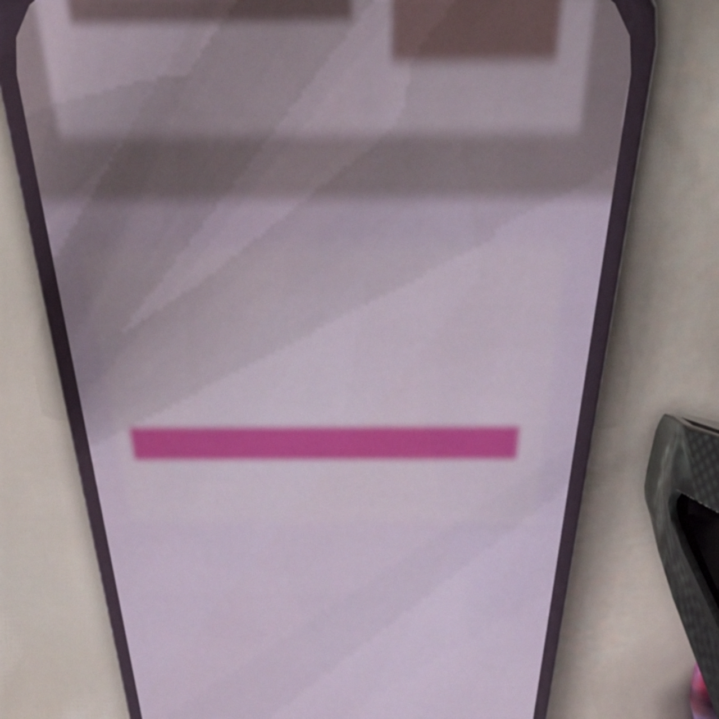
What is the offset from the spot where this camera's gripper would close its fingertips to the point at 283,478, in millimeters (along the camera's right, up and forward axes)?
(-6, -2, 4)

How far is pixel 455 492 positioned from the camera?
101 millimetres

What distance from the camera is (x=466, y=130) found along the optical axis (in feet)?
0.260

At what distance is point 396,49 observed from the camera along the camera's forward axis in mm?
76

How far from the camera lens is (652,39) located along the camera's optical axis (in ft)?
0.247

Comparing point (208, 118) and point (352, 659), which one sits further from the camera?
point (352, 659)

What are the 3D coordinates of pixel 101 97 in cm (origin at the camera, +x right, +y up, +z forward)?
(-3.0, 3.1, 7.8)

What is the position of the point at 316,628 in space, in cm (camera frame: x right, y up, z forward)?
(-0.7, -4.5, 11.2)

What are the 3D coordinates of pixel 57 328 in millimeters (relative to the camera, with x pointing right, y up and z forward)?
(-41, 4, 91)

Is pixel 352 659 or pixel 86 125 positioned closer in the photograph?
pixel 86 125

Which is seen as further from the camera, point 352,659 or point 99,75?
point 352,659

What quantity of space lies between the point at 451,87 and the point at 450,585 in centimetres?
7.5

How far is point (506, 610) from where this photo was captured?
110 millimetres

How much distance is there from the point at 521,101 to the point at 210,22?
1.44 inches

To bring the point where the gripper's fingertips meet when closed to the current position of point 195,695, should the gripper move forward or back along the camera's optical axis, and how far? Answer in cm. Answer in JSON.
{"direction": "forward", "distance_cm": 2.3}

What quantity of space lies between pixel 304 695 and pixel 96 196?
9.1 cm

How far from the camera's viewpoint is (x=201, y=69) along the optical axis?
3.03 inches

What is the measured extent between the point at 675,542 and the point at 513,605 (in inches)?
1.27

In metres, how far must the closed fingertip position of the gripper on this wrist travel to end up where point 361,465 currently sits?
0.006

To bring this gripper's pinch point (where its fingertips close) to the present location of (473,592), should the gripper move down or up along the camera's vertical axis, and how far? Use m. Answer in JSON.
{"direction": "down", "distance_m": 0.022}

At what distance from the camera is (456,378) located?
0.304ft

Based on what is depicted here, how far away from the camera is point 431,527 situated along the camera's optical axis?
103 mm

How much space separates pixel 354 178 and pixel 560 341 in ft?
0.115

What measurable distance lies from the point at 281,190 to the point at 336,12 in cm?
2.1

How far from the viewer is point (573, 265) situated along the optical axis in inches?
3.38
